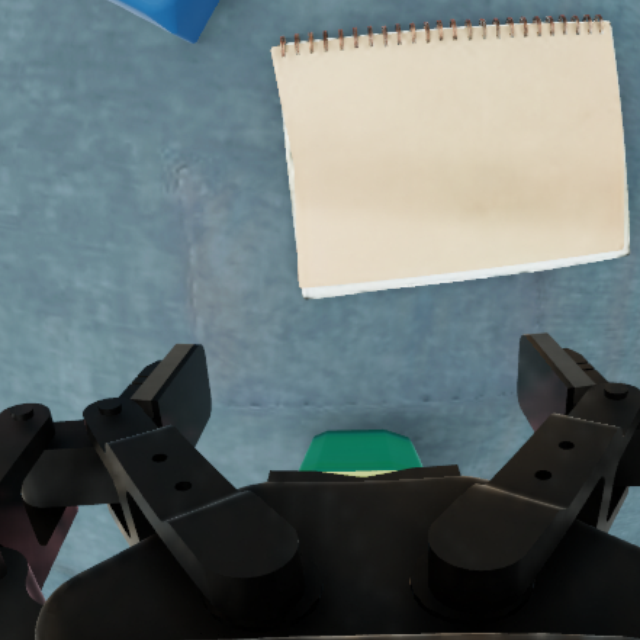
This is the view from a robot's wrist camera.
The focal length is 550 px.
Prompt: Say the depth of the notebook at (443, 137). (in m) Return JSON.
Response: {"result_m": 0.299}

Prompt: Tell me the distance from the viewpoint to the surface at (440, 200). (in m) Return JSON.
Response: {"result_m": 0.312}

Prompt: What's the camera depth reading for the surface at (395, 537) (m)? Return JSON.
Response: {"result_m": 0.072}

